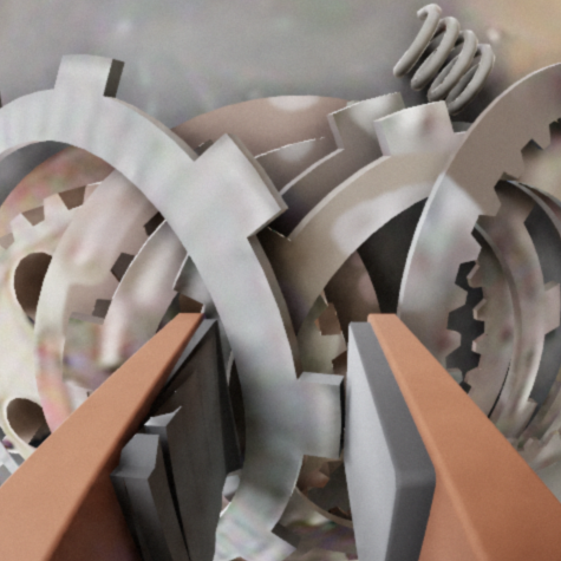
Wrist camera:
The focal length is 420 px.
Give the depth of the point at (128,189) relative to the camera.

About 65 millimeters.

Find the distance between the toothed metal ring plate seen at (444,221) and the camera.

About 67 millimeters.

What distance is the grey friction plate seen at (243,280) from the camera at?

About 57 millimeters.

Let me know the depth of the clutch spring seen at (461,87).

About 78 millimeters.

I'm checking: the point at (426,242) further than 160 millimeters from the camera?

Nope.

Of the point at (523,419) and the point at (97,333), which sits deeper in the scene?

The point at (523,419).

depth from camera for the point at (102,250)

About 67 millimeters.

